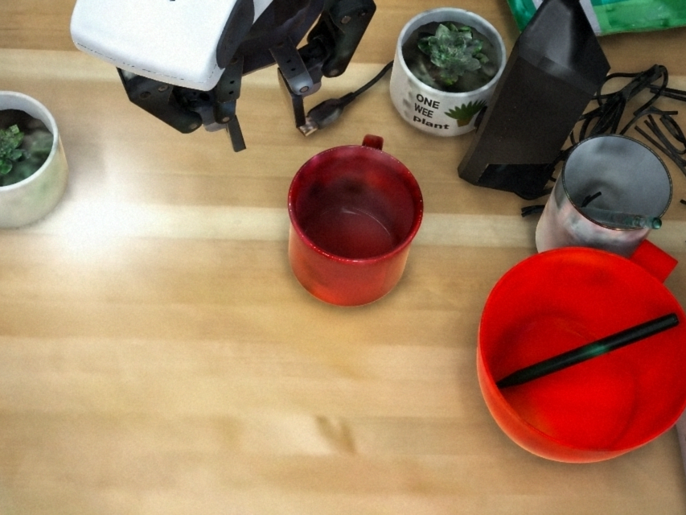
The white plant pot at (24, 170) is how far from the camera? Estimated at 79.8 cm.
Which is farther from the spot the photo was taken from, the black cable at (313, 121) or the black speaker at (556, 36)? The black cable, I'd say.
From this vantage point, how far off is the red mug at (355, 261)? Maybe 73.5 cm.
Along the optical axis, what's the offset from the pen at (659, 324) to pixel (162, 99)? Roughly -14.1 cm.
